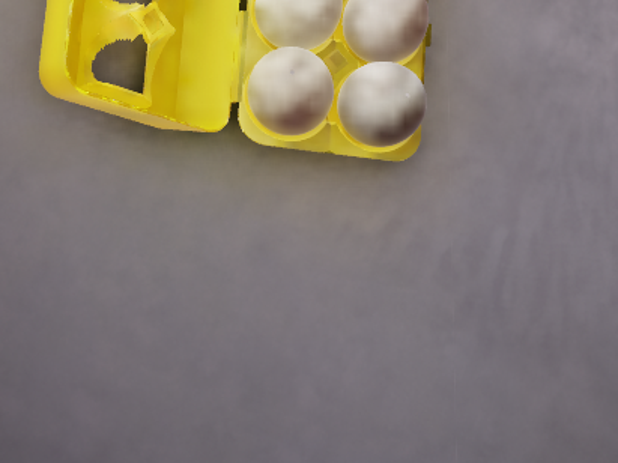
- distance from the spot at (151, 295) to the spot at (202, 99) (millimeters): 98
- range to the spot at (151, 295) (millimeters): 639
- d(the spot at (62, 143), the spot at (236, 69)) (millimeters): 91
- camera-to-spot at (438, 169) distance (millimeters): 686
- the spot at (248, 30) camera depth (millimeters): 649
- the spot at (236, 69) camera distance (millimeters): 641
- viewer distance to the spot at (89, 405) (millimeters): 623
